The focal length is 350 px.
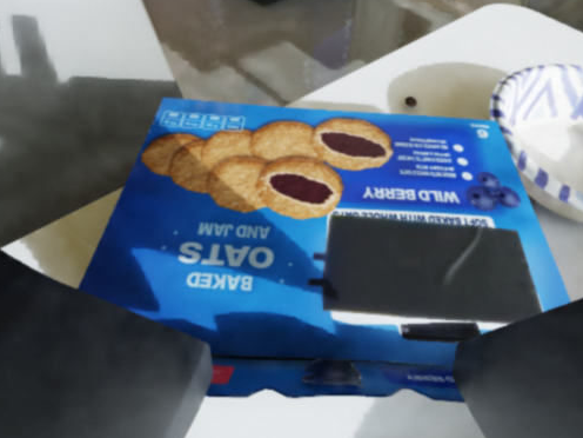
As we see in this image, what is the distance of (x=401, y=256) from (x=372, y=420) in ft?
0.243

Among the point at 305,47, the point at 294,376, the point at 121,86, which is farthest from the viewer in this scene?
the point at 305,47

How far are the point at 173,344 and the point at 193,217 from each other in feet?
0.295

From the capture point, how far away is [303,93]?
62.51 inches

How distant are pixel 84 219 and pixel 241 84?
1.529m

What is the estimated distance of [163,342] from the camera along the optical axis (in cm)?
7.5

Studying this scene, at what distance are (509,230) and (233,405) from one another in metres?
0.148

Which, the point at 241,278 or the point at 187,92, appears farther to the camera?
the point at 187,92

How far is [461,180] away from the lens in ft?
0.573

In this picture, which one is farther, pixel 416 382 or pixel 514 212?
pixel 514 212

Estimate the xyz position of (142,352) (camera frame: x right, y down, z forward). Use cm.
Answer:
(-2.8, 2.5, 6.7)

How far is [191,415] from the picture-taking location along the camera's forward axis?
0.087 metres

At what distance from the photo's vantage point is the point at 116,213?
164 mm

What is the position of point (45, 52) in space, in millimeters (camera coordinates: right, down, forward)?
(-239, -161, 385)

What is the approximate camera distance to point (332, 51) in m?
1.801

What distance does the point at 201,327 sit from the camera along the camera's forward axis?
132mm

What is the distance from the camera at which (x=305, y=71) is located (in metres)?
1.692

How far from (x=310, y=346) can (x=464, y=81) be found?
0.913ft

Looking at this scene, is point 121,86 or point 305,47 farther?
point 305,47

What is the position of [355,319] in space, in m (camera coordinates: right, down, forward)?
(0.025, 0.039, 0.131)

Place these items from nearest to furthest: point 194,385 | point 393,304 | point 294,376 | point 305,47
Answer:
point 194,385 < point 294,376 < point 393,304 < point 305,47

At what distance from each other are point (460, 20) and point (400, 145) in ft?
0.864

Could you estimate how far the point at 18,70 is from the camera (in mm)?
380
